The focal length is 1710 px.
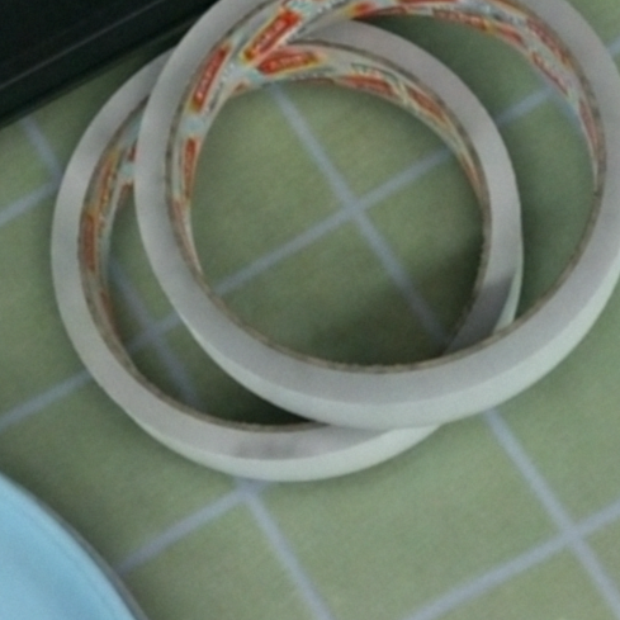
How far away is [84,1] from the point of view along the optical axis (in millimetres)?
356

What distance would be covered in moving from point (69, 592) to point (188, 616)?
0.083ft

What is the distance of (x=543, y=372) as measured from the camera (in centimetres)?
30.9

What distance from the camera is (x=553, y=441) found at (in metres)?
0.327

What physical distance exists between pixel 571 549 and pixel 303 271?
7.6 centimetres

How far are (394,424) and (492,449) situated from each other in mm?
29

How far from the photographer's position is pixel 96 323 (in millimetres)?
327

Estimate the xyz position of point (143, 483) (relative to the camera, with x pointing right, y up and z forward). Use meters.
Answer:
(-0.032, -0.034, 0.335)

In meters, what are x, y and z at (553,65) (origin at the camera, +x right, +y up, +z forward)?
(0.046, 0.046, 0.322)

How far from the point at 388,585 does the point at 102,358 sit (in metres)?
0.069

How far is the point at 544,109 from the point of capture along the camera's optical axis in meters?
0.347

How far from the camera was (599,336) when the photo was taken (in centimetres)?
33.1

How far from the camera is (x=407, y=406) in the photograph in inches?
11.67

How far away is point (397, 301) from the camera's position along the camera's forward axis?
339 mm

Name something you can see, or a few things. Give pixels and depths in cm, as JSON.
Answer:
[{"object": "white tape roll", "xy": [586, 287], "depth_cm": 29.7}]
